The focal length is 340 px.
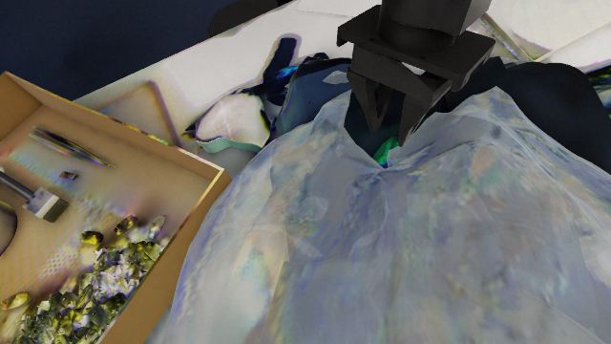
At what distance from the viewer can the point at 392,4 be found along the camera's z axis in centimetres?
21.7

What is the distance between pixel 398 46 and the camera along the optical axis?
0.238m

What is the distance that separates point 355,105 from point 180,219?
232mm

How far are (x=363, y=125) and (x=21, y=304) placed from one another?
0.398 m

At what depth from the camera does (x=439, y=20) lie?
210mm

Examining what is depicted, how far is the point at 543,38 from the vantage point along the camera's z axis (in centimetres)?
40.0

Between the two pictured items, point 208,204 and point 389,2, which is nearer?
point 389,2

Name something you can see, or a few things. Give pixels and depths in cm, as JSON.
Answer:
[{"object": "white curved scrap", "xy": [248, 124], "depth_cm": 39.4}, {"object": "metal hammer", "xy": [50, 208], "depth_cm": 37.6}]

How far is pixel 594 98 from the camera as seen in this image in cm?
33.7

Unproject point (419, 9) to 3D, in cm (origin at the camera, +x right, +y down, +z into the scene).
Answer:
(7.0, -10.0, 20.9)

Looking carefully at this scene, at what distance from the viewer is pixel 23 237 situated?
384 mm

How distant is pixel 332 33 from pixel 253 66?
115mm

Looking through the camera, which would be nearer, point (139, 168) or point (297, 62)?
point (139, 168)

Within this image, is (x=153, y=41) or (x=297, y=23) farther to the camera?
(x=153, y=41)

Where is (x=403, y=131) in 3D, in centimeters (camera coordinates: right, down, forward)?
(8.4, -3.5, 29.2)

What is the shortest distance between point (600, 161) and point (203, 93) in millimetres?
442

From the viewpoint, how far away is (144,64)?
1.527 m

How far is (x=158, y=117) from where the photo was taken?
447mm
